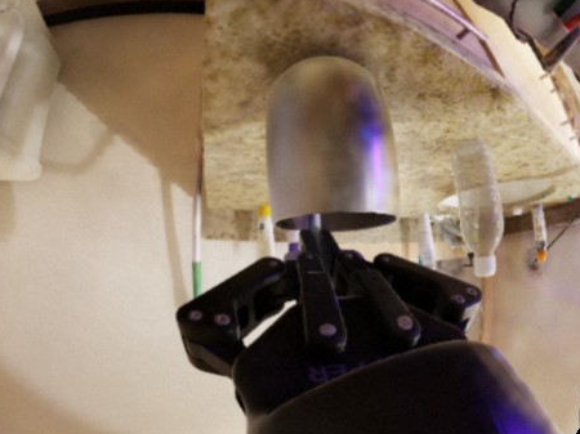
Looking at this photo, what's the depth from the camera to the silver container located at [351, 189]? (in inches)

4.6

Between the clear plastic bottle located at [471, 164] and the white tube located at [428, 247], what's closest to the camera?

clear plastic bottle

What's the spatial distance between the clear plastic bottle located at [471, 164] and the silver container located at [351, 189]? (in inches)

9.2

